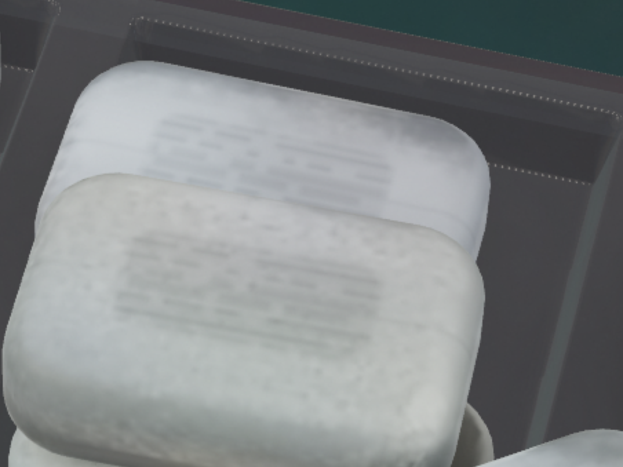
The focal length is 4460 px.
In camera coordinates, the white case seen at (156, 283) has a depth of 873 mm.
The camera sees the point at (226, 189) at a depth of 927 mm.
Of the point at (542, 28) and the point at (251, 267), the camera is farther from the point at (542, 28).
